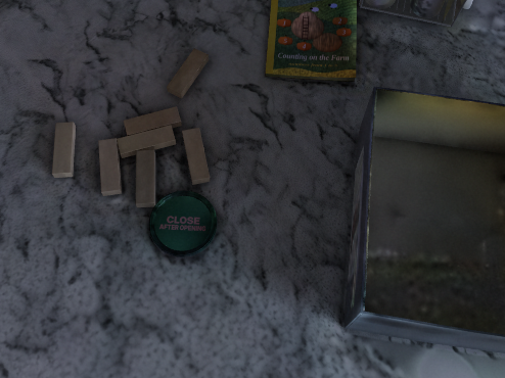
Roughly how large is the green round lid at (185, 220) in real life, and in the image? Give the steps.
True size ≈ 8.7 cm
Edge pixels: (159, 248), (207, 199)
Apparent size = sqrt((207 - 159)^2 + (248 - 199)^2) = 69 px
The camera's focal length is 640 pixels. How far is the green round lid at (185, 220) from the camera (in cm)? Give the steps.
Depth = focal length * true size / apparent size = 640 * 8.7 / 69 = 80.7 cm
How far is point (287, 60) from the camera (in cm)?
92.9
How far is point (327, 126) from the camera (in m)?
0.89
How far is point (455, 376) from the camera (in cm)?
74.1
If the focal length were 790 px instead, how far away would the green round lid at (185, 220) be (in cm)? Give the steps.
Depth = focal length * true size / apparent size = 790 * 8.7 / 69 = 99.6 cm
